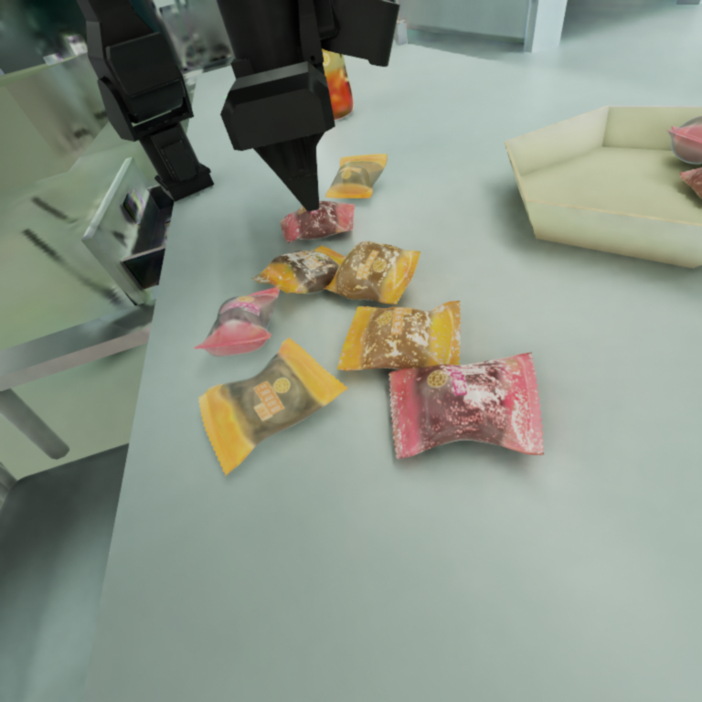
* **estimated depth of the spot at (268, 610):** 14.5 cm
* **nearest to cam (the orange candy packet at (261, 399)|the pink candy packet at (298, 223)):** the orange candy packet
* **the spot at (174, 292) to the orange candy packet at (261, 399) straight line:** 19.4 cm
